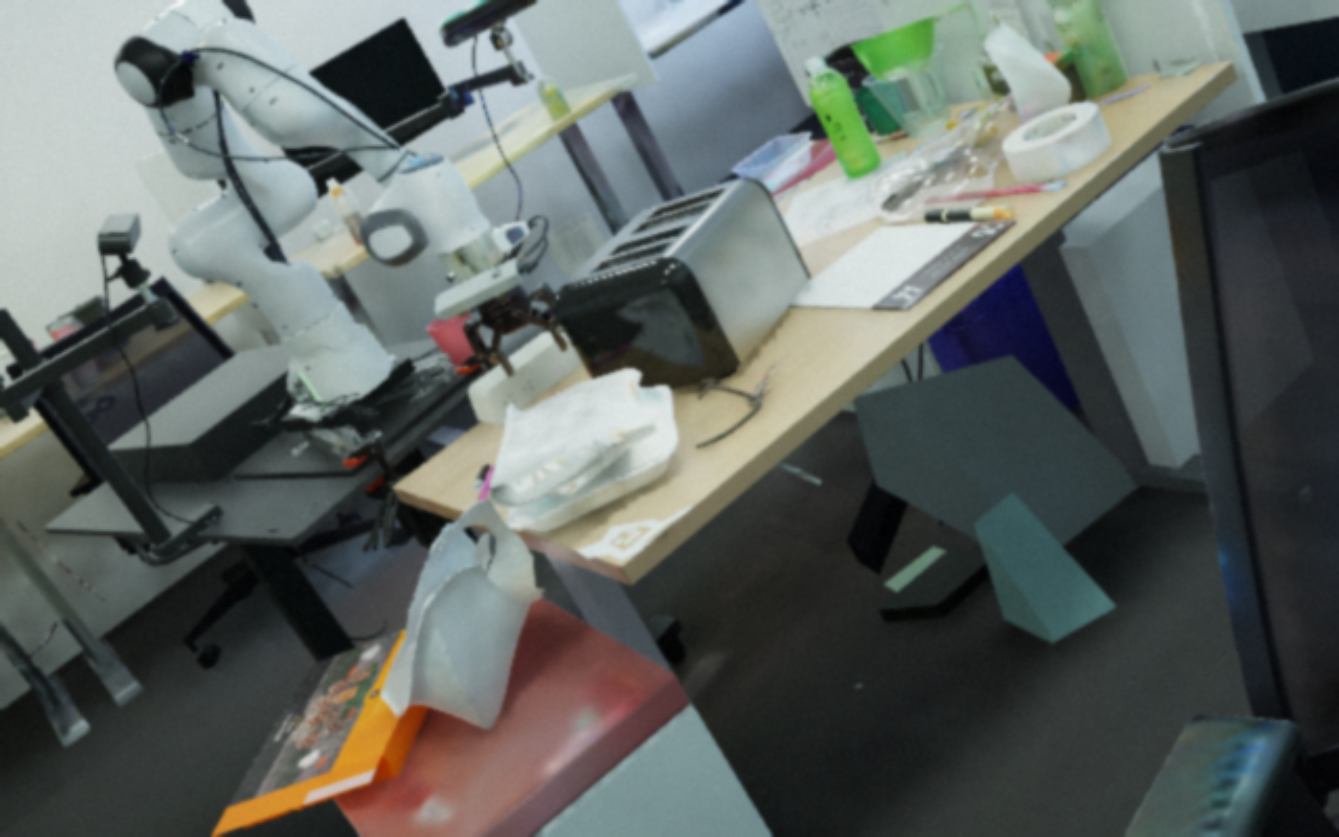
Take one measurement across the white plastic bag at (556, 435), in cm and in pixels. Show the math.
True size ≈ 20.7 cm
Endpoints: (494, 467), (639, 394)
Size in the image = √((639 − 494)² + (467 − 394)²) = 162 px
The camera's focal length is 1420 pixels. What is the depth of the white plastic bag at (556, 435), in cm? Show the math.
Distance = focal length × true size ÷ size in the image = 1420 × 20.7 ÷ 162 = 181.4 cm
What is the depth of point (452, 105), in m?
2.545
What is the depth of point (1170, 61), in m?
2.090
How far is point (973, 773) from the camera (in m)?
2.137
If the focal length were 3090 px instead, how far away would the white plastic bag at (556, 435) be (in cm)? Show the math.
Distance = focal length × true size ÷ size in the image = 3090 × 20.7 ÷ 162 = 394.8 cm
